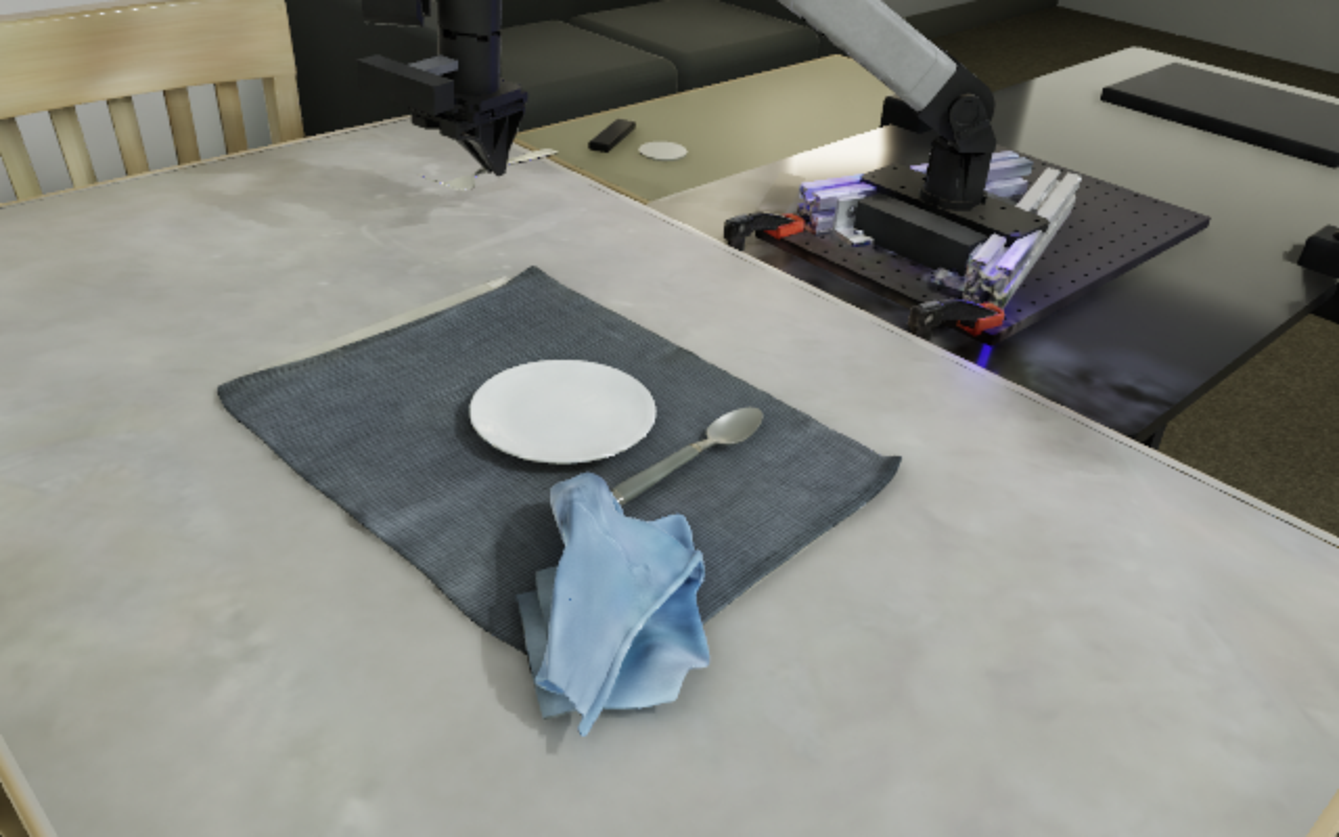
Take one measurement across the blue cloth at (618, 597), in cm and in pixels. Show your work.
Actual size ≈ 11.4 cm
Edge pixels: (521, 617), (702, 580)
Size in pixels = √((702 − 521)² + (617 − 580)²) = 185 px
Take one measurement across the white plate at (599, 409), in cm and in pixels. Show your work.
Actual size ≈ 14.0 cm
Edge pixels: (468, 411), (654, 411)
Size in pixels = 654 − 468 = 186 px
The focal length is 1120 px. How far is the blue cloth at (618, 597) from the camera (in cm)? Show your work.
Distance = focal length × actual size ÷ size in pixels = 1120 × 11.4 ÷ 185 = 69.0 cm
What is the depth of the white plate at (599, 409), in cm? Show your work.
Distance = focal length × actual size ÷ size in pixels = 1120 × 14.0 ÷ 186 = 84.3 cm
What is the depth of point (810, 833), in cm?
56.6
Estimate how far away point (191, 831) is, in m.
0.548
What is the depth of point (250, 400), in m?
0.857
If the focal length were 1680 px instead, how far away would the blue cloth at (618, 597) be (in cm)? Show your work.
Distance = focal length × actual size ÷ size in pixels = 1680 × 11.4 ÷ 185 = 103.5 cm
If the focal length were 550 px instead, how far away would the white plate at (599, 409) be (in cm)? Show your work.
Distance = focal length × actual size ÷ size in pixels = 550 × 14.0 ÷ 186 = 41.4 cm
